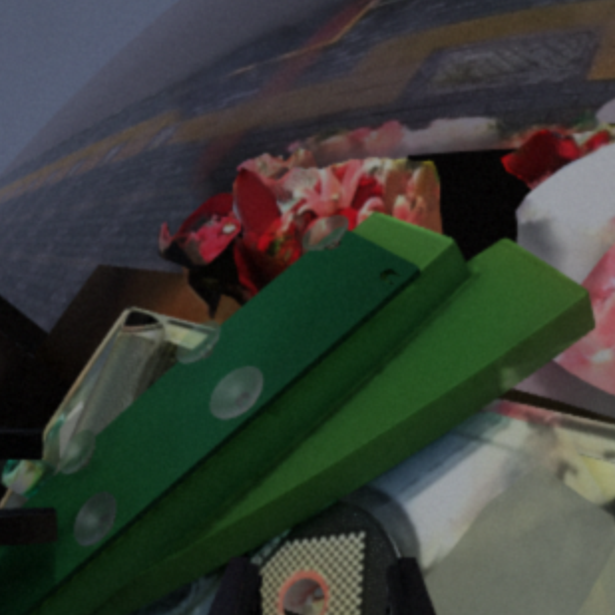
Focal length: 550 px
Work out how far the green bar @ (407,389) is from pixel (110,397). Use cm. Approximately 39.4 cm
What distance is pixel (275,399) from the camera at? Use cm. Approximately 36.4 cm
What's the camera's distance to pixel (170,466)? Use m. Approximately 0.360 m
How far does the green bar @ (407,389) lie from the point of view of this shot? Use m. Approximately 0.366 m
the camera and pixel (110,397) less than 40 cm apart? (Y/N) N
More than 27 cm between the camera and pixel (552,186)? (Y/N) Y
